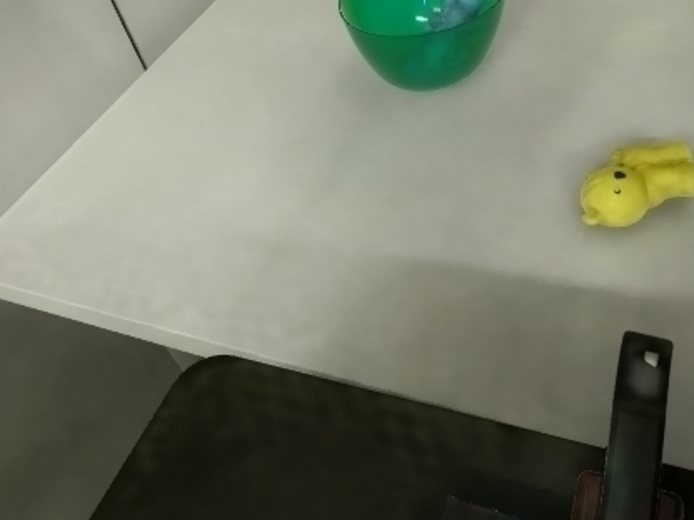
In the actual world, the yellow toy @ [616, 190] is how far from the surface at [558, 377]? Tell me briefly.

roughly 5.5 inches

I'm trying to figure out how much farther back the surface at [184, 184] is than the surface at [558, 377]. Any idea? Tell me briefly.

8.1 inches farther.

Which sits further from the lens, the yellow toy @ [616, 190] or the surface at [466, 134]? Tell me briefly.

Looks like the surface at [466, 134].

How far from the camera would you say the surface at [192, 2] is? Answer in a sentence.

It's roughly 32.4 inches from the lens.

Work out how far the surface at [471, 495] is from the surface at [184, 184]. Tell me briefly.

Around 17.0 inches.

